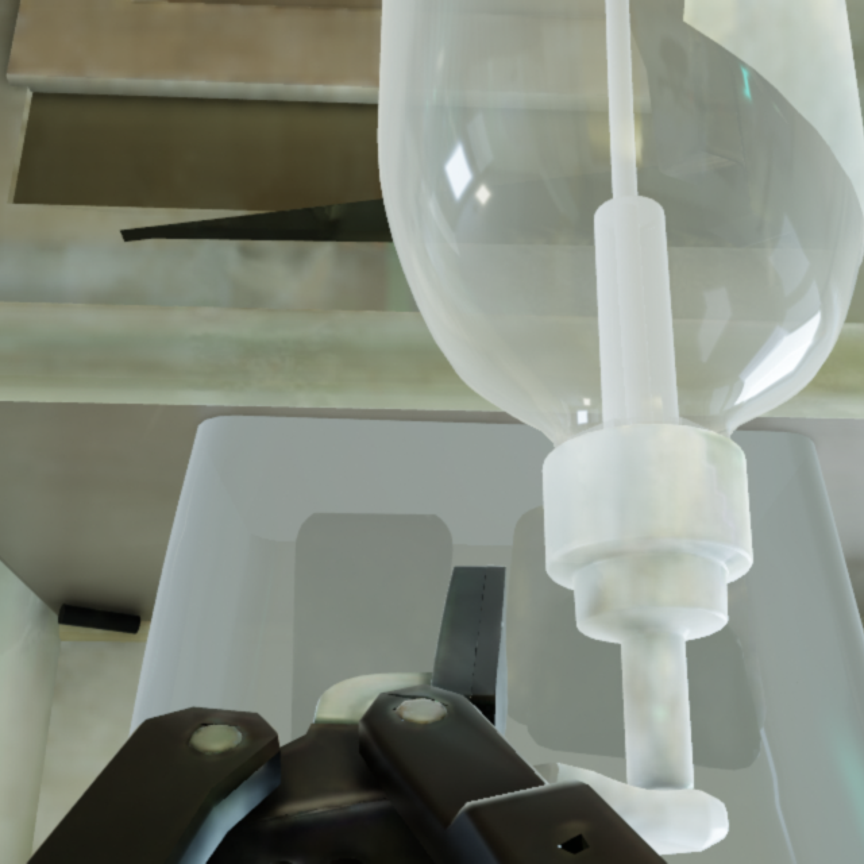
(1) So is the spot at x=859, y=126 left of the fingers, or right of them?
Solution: Right.
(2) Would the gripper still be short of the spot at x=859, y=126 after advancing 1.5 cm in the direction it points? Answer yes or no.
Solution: yes
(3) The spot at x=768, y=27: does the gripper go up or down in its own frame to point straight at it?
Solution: Go up.
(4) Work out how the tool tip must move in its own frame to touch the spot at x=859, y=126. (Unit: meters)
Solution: Shift 0.020 m right, 0.065 m up and 0.035 m forward.
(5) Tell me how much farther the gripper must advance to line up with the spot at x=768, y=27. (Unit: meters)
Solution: 0.018 m.
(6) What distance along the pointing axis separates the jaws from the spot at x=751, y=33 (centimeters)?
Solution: Still 1.5 cm.
